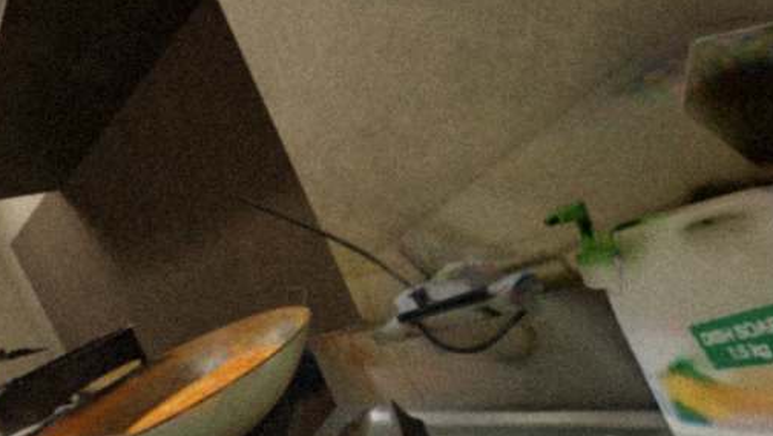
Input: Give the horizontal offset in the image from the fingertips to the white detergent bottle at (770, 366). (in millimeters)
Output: 340 mm right
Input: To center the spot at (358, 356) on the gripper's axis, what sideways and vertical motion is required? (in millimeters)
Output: 17 mm right, 131 mm down
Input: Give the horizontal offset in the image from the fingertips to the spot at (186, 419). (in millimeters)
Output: 210 mm left
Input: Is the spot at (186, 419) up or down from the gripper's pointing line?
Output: down
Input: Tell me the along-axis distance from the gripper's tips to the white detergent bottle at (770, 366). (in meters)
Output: 0.074 m
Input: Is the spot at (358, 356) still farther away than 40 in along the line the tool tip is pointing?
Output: no
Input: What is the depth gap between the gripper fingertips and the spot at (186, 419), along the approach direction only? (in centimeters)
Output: 24.0 cm
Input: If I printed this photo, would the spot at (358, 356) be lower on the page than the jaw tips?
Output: no
